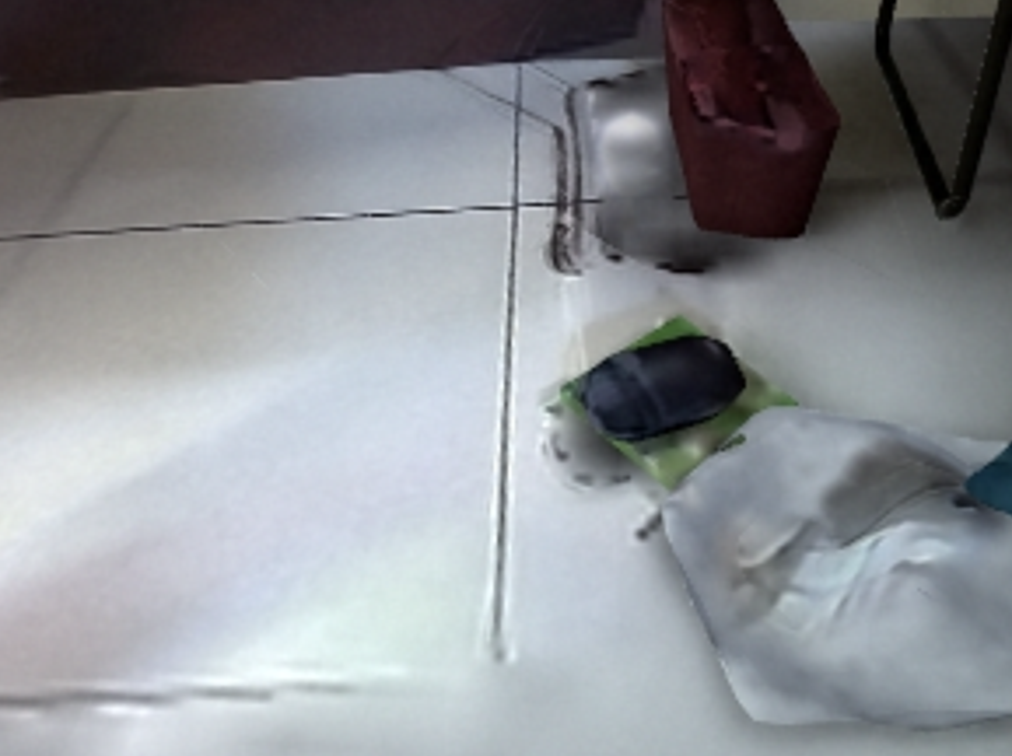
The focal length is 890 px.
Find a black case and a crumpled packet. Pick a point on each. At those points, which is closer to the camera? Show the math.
Black case: pixel (646, 386), depth ≈ 50.4 cm
Crumpled packet: pixel (842, 561), depth ≈ 44.8 cm
Depths: 44.8 < 50.4
Closer: crumpled packet
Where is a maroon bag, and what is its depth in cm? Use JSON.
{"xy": [765, 89], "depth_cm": 61.2}
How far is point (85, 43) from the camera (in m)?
0.907
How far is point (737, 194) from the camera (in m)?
0.620
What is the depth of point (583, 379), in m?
0.519
